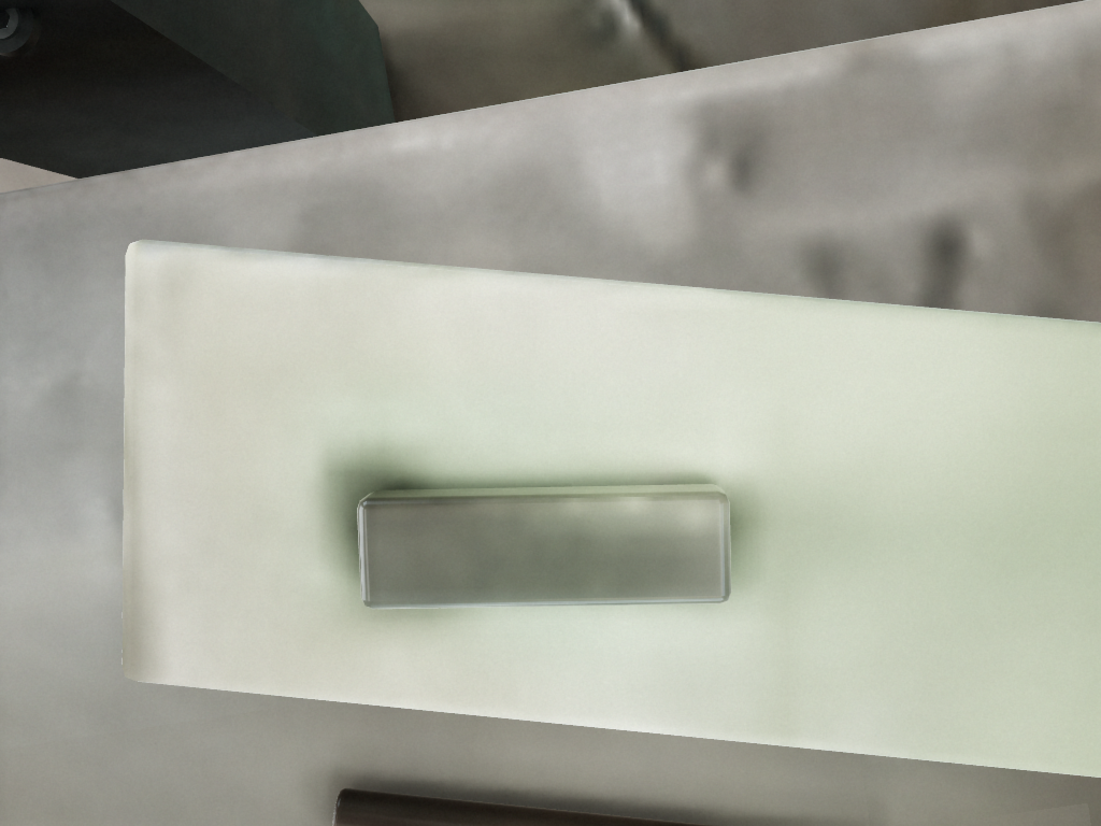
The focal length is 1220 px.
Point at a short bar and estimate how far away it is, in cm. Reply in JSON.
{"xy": [595, 545], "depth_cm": 20.1}
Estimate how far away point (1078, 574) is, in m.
0.210
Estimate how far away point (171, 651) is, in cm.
21.8
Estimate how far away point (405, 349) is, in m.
0.212
